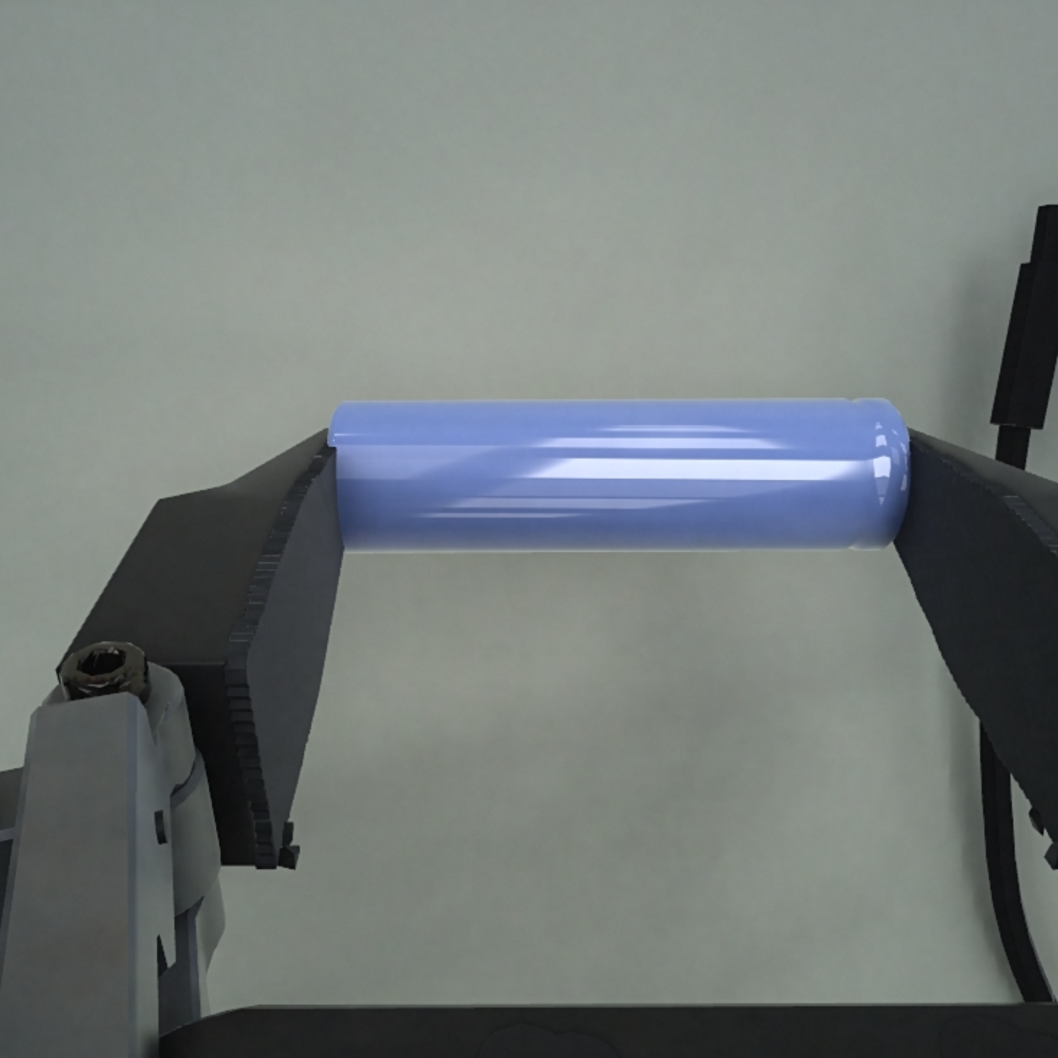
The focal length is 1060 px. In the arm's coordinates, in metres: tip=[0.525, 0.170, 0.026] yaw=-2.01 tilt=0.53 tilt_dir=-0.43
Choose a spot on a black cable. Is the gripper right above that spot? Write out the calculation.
Black cable: pixel (1031, 317)
Where the gripper would land: (575, 475)
Offset right in the picture ≈ 0.069 m
Offset up in the picture ≈ 0.022 m
Picture right, in the arm's axes = (cos(yaw), sin(yaw)) = (cos(-2.01), sin(-2.01)) = (-0.425, -0.905)
Picture up, in the arm's axes = (-sin(yaw), cos(yaw)) = (0.905, -0.425)
Move = offset right * picture right + offset up * picture up = 0.069 * (-0.425, -0.905) + 0.022 * (0.905, -0.425) = (-0.009, -0.072) m
Goal = tip + move = (0.525, 0.170) + (-0.009, -0.072) = (0.516, 0.098) m
Length of the move = sqrt((-0.009)^2 + (-0.072)^2) = 0.073 m
Lined up (within 0.02 m)? 0.073 >= 0.02, so no
